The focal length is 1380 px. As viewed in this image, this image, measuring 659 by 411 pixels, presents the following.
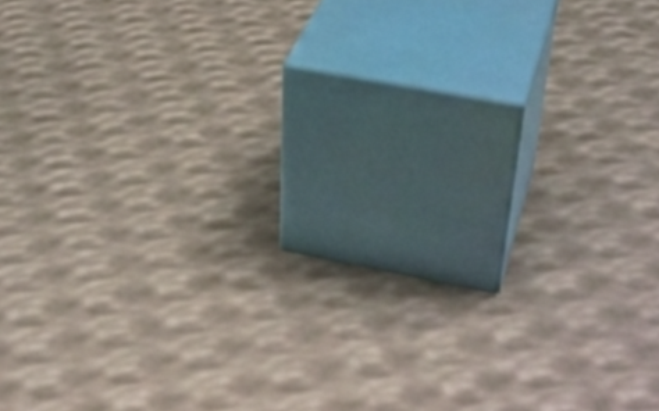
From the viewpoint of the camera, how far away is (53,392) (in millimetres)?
195

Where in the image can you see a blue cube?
[430, 86]

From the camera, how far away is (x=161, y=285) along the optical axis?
0.214m

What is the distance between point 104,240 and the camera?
22.2cm

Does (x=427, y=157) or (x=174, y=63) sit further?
(x=174, y=63)

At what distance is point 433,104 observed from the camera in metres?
0.198

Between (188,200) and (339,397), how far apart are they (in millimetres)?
51

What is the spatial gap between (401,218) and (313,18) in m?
0.033

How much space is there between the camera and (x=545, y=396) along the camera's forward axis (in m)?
0.198

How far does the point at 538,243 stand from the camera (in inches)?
8.89

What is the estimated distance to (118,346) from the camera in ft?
0.666

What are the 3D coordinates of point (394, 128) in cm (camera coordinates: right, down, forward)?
(0.9, -1.1, 20.2)

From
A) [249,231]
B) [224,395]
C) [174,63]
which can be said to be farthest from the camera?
[174,63]

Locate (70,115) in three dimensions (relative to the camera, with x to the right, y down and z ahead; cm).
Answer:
(-4.7, -1.6, 25.1)

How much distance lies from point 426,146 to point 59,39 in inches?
3.96

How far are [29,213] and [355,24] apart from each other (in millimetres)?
63

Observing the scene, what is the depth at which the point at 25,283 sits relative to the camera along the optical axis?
0.699ft

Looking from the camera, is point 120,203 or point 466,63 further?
point 120,203
